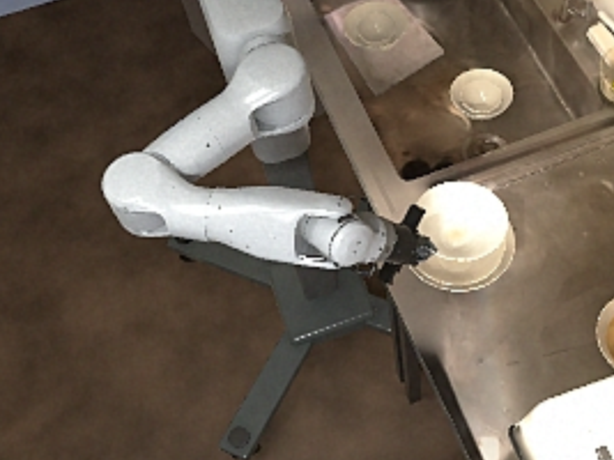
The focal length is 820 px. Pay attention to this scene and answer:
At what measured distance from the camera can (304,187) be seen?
6.217 feet

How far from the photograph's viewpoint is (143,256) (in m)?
2.747

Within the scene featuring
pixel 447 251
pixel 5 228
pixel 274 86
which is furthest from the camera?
pixel 5 228

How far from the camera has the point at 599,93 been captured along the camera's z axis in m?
1.753

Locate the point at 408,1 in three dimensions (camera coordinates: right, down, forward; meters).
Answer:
(0.272, -0.614, 2.186)

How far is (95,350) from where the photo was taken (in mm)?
2593

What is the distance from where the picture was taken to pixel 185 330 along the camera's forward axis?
2.585 m

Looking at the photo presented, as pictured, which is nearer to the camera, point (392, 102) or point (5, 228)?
point (392, 102)

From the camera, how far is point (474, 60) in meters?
2.045

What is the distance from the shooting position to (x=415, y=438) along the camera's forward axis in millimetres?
2301

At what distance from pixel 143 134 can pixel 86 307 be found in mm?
679

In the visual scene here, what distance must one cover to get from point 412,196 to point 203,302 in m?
1.125

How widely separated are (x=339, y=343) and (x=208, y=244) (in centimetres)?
50.3

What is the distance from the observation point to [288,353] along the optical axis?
235.6 cm

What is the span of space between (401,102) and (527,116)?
1.018 feet

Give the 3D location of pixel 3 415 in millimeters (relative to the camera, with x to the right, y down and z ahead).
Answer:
(-864, 533, 2526)

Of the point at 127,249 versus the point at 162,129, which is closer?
the point at 127,249
